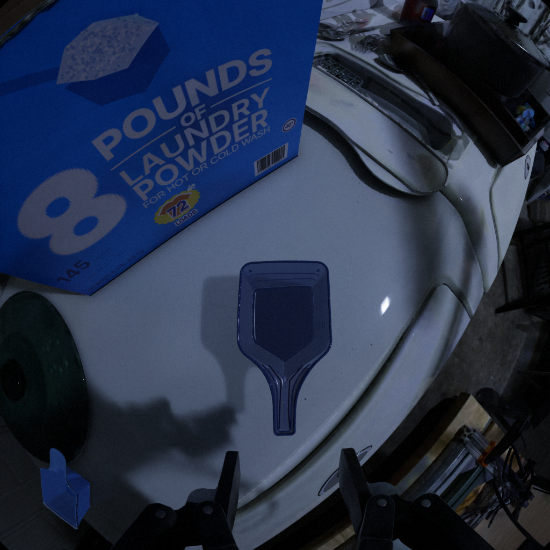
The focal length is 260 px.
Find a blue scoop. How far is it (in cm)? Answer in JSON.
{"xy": [288, 316], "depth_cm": 24.5}
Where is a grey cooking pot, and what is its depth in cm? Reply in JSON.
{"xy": [482, 60], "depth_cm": 23.3}
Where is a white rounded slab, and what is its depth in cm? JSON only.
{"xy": [367, 124], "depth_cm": 27.4}
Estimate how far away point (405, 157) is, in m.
0.27
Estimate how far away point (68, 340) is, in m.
0.23
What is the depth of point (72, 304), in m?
0.25
